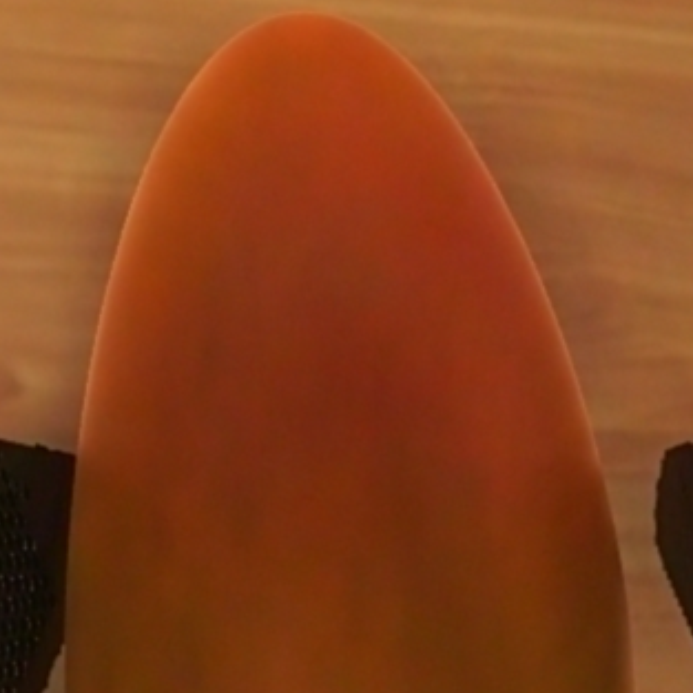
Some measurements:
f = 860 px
> Who's farther from the camera here, the spot at pixel (592, 160) or the spot at pixel (300, 381)?
spot at pixel (592, 160)
> Tell me how far into the scene the spot at pixel (381, 578) sits, measured from the camera. Use inches.
2.6
> Measure how much further back the spot at pixel (627, 295) is relative to the spot at pixel (448, 687). Use inches.
2.5
> The spot at pixel (209, 147) closer than 7 in to the lens? Answer yes or no.
Yes.
